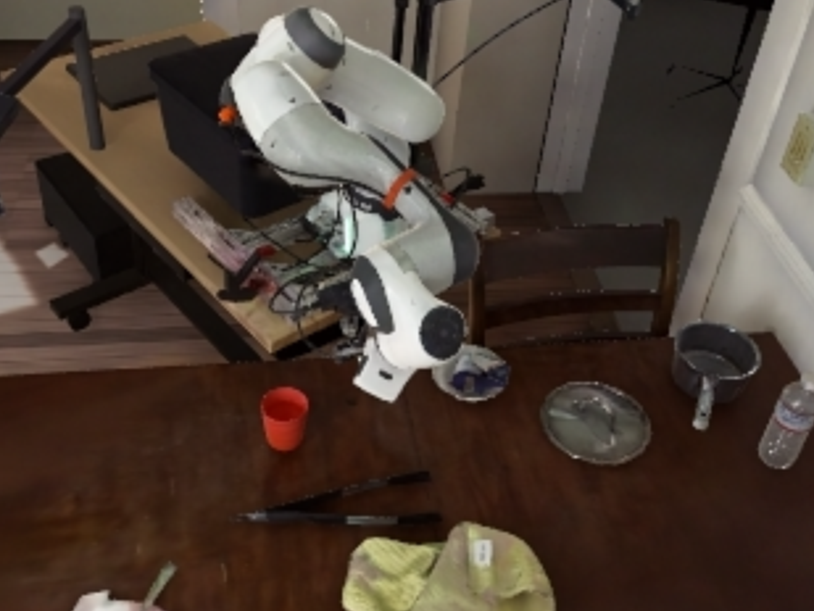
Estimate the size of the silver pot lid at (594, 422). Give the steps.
Physical size ~ 18.6 cm
Edges: (560, 387), (631, 459)
Apparent size = sqrt((631 - 560)**2 + (459 - 387)**2) = 101 px
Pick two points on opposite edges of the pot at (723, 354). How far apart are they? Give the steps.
Physical size ~ 15.5 cm
Edges: (674, 334), (737, 397)
Apparent size = sqrt((737 - 674)**2 + (397 - 334)**2) = 89 px
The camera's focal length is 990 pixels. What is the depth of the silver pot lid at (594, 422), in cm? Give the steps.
Distance = focal length * physical size / apparent size = 990 * 18.6 / 101 = 182.3 cm
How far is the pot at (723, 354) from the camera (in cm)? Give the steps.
Distance = focal length * physical size / apparent size = 990 * 15.5 / 89 = 172.4 cm
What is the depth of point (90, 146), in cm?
222.4
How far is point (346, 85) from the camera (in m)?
1.639
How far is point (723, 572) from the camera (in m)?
1.515
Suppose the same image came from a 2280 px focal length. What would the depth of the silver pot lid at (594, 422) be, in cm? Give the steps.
Distance = focal length * physical size / apparent size = 2280 * 18.6 / 101 = 419.9 cm
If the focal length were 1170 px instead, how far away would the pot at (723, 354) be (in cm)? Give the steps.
Distance = focal length * physical size / apparent size = 1170 * 15.5 / 89 = 203.8 cm
